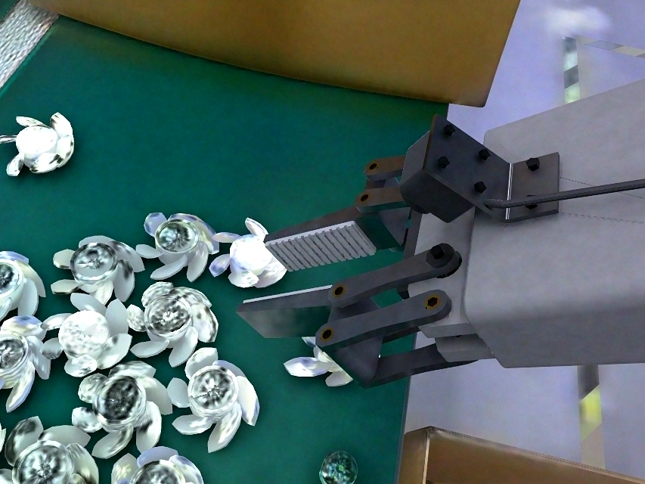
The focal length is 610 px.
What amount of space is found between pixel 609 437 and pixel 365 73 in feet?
3.170

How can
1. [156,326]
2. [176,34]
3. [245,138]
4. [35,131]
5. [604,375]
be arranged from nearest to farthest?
1. [156,326]
2. [35,131]
3. [245,138]
4. [176,34]
5. [604,375]

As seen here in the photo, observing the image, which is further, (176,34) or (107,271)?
(176,34)

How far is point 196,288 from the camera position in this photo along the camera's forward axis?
1.266 feet

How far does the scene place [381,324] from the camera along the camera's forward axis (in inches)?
8.64

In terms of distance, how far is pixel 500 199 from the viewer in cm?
21.1

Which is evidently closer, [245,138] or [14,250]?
[14,250]

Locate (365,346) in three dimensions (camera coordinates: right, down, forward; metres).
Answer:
(0.017, 0.041, 0.242)

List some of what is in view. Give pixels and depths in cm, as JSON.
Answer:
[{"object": "fan", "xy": [249, 252], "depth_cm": 38.5}]

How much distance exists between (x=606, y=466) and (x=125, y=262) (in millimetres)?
1060

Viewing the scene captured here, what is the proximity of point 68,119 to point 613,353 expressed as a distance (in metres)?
0.406

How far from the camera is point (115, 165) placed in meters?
0.436

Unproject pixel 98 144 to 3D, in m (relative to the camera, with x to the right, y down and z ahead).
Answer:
(-0.164, -0.071, 0.445)

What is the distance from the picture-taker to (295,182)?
44.7 cm

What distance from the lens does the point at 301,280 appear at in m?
0.399

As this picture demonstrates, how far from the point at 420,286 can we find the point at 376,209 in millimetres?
53

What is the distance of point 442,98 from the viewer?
0.511 m

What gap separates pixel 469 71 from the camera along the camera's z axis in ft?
1.606
